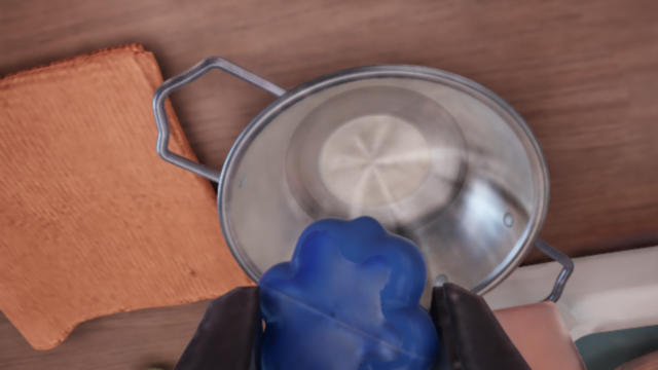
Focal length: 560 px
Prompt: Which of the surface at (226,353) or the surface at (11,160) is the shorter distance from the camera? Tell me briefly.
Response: Looks like the surface at (226,353).

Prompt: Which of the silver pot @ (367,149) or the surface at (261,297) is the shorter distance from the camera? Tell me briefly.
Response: Looks like the surface at (261,297).

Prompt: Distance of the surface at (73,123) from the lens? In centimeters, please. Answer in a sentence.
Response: The camera is 17.3 centimetres from the surface at (73,123).

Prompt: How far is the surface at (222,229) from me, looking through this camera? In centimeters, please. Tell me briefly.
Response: 16.8 centimetres or so.

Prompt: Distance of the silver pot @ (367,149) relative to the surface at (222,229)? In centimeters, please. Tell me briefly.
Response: ~5.4 centimetres

